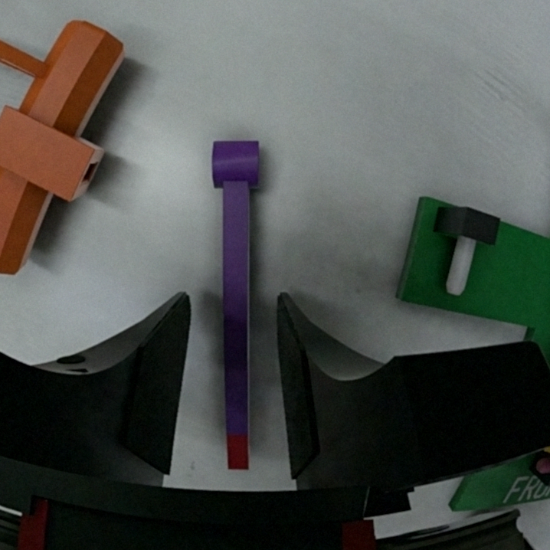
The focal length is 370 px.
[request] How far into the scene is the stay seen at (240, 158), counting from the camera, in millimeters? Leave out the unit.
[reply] 136
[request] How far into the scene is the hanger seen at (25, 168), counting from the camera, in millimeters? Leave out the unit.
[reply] 113
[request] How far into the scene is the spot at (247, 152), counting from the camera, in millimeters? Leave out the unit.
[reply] 136
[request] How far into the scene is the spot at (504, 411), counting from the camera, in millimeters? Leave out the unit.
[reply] 31
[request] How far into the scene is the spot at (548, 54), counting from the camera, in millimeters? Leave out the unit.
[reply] 151
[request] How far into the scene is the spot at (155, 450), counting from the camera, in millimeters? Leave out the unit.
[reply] 95
